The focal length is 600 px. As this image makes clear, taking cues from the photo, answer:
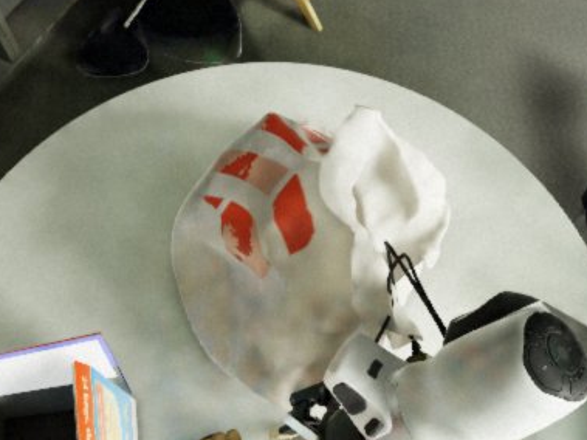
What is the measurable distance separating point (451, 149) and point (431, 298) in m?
0.246

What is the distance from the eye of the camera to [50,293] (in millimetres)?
785

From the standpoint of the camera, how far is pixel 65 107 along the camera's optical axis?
2217 mm

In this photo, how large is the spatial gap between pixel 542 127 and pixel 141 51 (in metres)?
1.559

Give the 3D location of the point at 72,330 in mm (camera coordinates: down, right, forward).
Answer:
(138, -277, 764)

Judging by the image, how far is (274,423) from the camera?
72.2 centimetres

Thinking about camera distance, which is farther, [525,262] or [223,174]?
[525,262]

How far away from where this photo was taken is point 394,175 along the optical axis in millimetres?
734

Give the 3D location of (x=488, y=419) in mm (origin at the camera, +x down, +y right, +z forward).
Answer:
(146, 144, 441)

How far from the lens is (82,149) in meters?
0.884

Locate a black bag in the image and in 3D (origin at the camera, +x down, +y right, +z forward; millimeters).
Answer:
(202,13), at (-754, -331, 2170)

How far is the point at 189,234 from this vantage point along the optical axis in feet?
2.448

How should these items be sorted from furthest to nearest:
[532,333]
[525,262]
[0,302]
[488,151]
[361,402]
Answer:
1. [488,151]
2. [525,262]
3. [0,302]
4. [361,402]
5. [532,333]

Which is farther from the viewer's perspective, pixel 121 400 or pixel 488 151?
pixel 488 151

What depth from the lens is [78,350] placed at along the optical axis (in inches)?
21.39

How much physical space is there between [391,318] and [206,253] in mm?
258

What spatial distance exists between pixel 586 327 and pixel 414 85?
170.3 cm

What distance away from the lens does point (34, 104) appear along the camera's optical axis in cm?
221.8
